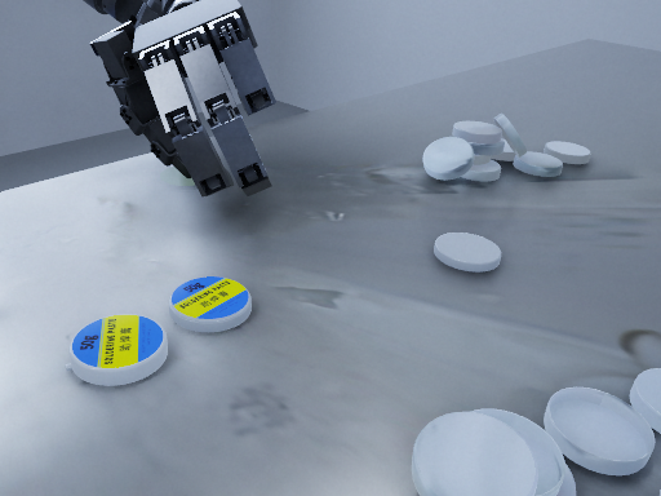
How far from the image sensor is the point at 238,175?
468 millimetres

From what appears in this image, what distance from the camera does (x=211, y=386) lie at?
0.32m

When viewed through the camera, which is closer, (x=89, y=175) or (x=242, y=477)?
(x=242, y=477)

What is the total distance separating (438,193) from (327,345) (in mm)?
269

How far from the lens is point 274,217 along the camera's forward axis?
505 mm

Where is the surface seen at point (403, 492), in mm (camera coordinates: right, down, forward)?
(33, 111, 270)

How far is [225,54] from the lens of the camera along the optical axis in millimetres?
459

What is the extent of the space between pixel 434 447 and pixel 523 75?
98.6cm

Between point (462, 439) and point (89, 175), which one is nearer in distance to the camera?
point (462, 439)

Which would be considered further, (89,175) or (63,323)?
(89,175)

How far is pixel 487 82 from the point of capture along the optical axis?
1028 millimetres

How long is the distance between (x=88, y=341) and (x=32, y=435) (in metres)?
0.06

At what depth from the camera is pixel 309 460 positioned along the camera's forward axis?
0.28 m

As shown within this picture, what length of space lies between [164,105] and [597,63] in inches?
43.62

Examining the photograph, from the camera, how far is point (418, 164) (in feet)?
2.12

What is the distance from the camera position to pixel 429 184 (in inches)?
23.56

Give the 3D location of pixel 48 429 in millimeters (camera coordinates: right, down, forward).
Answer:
(-136, 87, 287)
